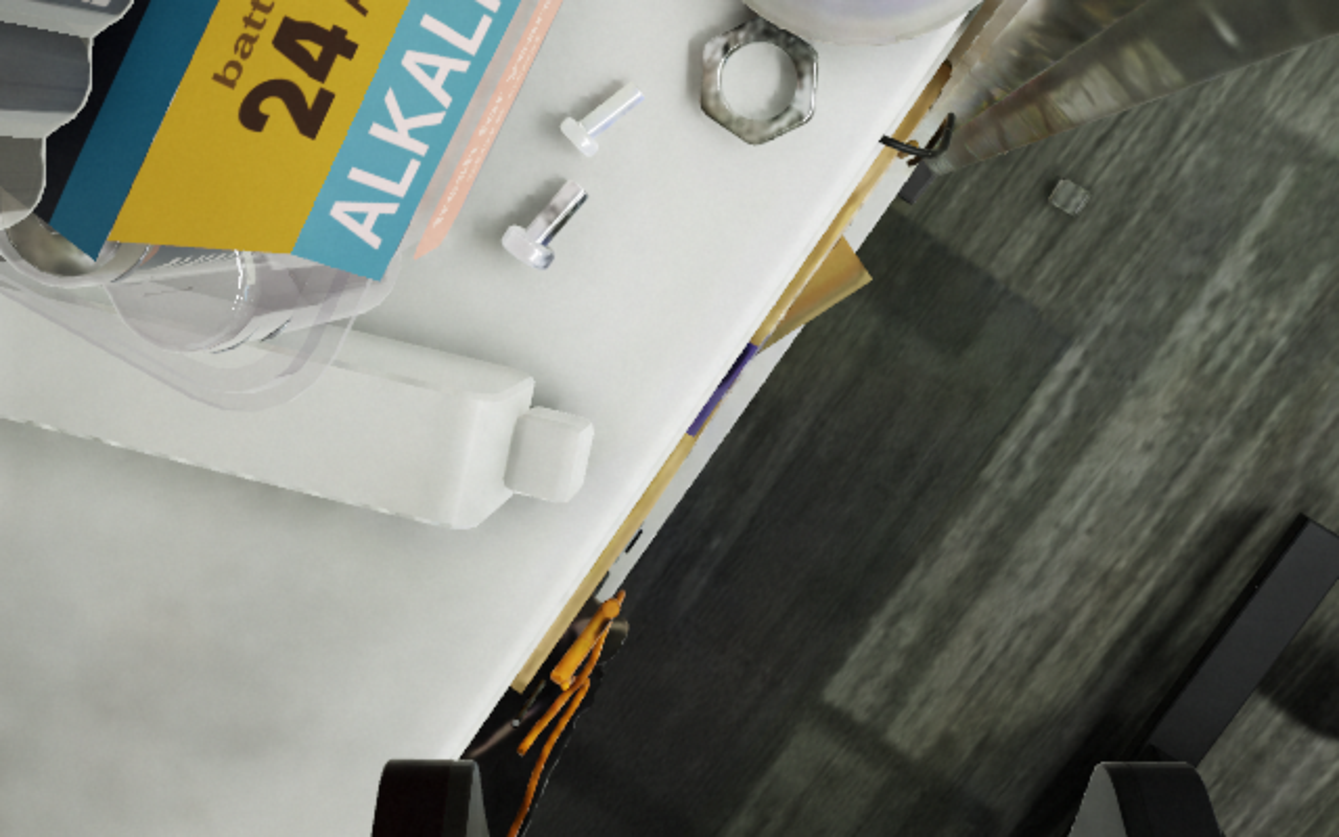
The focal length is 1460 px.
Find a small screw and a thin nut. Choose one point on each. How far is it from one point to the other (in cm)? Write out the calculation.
Small screw: pixel (586, 134), depth ≈ 18.2 cm
Thin nut: pixel (781, 122), depth ≈ 18.1 cm
Gap across the image ≈ 2.4 cm
Depth gap = 18.2 − 18.1 = 0.1 cm
Distance = √(gap across the image² + depth gap²) = √(2.4² + 0.1²) = 2.4 cm
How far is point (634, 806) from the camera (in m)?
1.665
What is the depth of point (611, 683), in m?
1.646
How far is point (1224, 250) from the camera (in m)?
1.489
